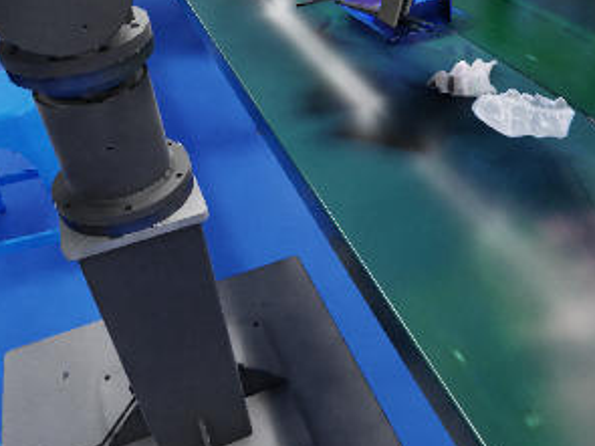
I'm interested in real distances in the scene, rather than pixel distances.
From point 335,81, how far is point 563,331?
385 mm

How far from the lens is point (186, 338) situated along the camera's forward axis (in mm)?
684

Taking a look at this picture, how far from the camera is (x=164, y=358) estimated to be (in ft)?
2.267

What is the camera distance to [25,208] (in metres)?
1.805

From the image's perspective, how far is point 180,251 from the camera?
1.989 feet

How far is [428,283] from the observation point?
1.411 feet

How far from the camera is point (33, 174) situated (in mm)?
1730

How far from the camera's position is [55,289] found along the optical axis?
1538 millimetres

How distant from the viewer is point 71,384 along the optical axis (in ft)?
3.104

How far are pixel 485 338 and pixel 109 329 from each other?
40.0cm

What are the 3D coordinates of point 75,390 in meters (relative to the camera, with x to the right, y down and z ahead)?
(-0.331, 0.246, 0.937)

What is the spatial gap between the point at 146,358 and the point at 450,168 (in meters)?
0.390

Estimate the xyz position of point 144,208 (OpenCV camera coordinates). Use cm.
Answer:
(-13.9, -1.5, 55.3)

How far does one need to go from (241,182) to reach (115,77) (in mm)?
1327

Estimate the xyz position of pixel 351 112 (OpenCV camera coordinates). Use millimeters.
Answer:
(57, -118, 617)

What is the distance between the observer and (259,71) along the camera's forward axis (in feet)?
2.316
